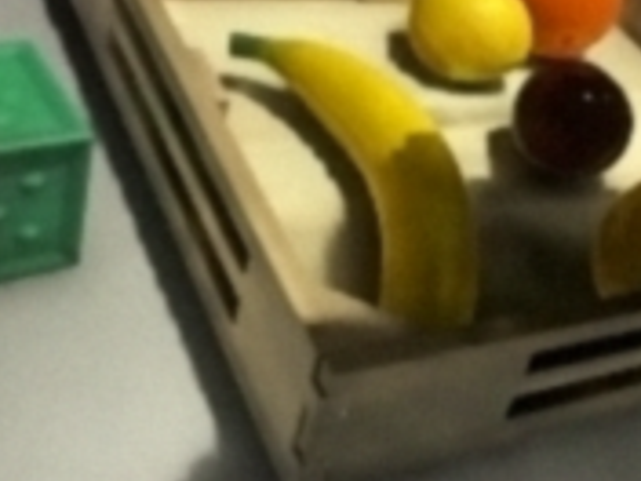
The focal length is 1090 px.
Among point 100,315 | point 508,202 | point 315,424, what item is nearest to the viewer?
point 315,424

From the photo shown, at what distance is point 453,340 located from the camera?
312 mm

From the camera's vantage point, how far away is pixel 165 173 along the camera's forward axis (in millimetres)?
409

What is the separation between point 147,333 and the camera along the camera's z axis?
0.369m

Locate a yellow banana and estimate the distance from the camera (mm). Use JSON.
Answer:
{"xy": [369, 136], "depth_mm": 417}

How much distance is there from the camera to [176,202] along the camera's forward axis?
1.307 feet

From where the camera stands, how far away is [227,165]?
1.158ft

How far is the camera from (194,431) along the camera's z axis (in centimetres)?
34.3

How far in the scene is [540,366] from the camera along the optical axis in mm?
338

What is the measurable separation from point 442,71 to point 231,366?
0.200 meters

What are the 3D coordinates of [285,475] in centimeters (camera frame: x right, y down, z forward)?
(-0.8, 6.7, 32.9)

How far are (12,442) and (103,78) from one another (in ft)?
0.609

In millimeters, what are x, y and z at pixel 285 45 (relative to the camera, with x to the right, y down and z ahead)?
(-13, -79, 452)

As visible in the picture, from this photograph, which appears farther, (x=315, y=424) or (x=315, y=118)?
(x=315, y=118)

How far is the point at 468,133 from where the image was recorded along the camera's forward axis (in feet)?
1.585

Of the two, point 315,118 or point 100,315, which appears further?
point 315,118

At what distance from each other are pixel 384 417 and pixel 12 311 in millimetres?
125

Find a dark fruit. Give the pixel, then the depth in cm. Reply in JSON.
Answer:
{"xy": [591, 136], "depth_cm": 43.6}

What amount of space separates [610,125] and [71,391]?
228 mm
